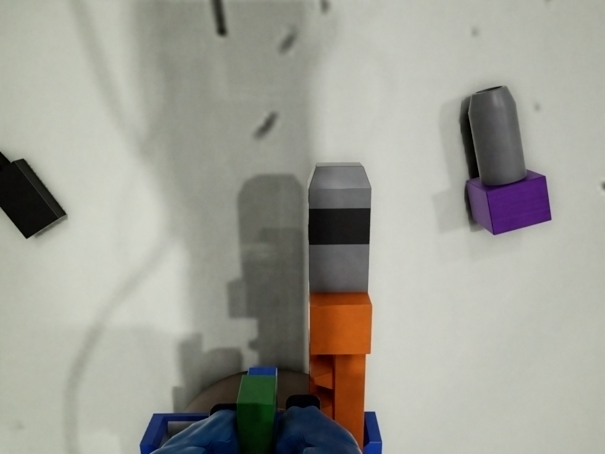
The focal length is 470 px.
the spot at pixel (371, 128) range from camera (millimeters) ... 169
the spot at pixel (475, 71) depth from viewpoint (millimeters) ... 164
range the bushing located at (495, 198) to the wedge located at (31, 204) (millimeters) ... 164
the bushing located at (495, 198) range from camera (millimeters) ... 156
estimated depth of the wedge located at (31, 204) (millimeters) ... 170
range to the rack located at (349, 227) (millimeters) ... 136
distance from the spot at pixel (399, 298) to the spot at pixel (398, 290) (millimeters) ... 4
depth of the spot at pixel (284, 339) (millimeters) ... 194
